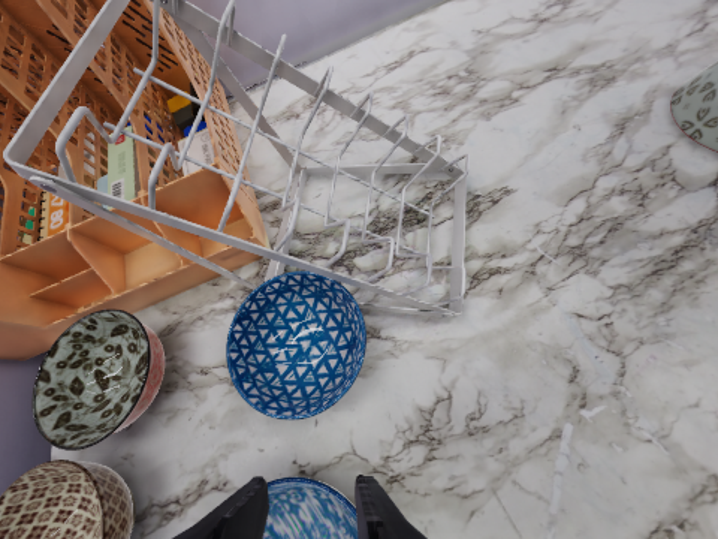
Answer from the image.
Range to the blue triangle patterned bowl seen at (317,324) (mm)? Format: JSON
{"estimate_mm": 278}
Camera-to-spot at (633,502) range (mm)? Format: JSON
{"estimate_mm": 219}
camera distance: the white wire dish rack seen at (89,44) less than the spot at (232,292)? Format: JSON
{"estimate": true}
